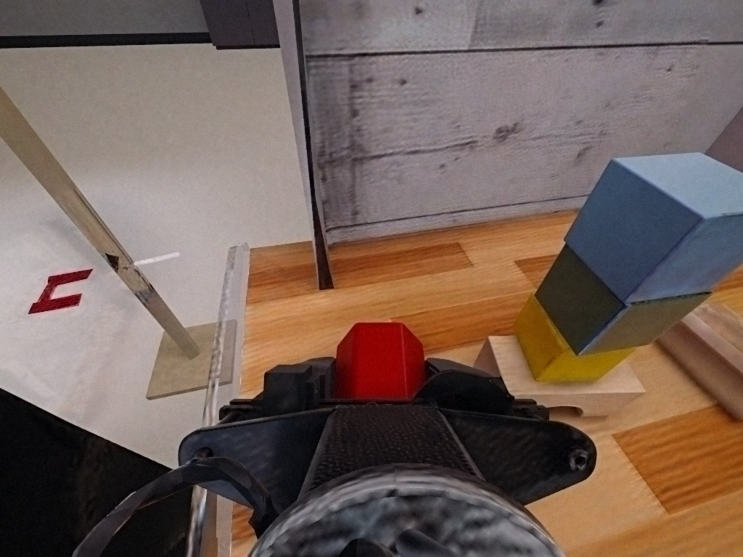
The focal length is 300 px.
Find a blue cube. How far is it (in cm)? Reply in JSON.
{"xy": [643, 209], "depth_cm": 7.8}
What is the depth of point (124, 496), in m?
0.333
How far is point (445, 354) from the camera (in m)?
0.174
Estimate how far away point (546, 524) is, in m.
0.122
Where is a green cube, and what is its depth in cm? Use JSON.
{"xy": [587, 305], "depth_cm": 10.1}
